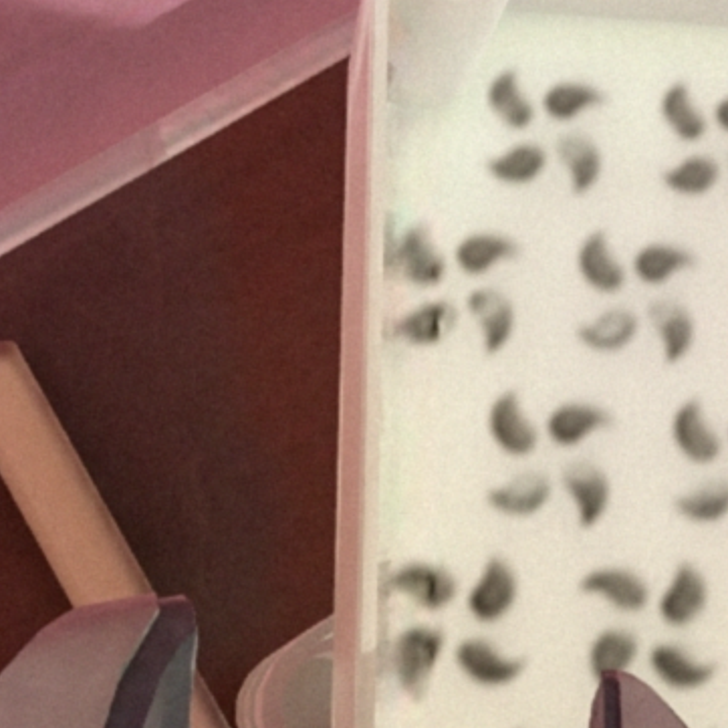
Input: How far away from the viewer does pixel (587, 464) sit? Use centimeters.
Output: Roughly 17.6 cm
Input: How far away from the viewer does pixel (692, 495) sit? Use centimeters.
Output: Roughly 17.7 cm
Input: How far away from the viewer does pixel (702, 245) sit? Use centimeters.
Output: Roughly 18.8 cm
Input: How far away from the viewer does pixel (557, 585) sit? Use centimeters.
Output: Roughly 17.1 cm
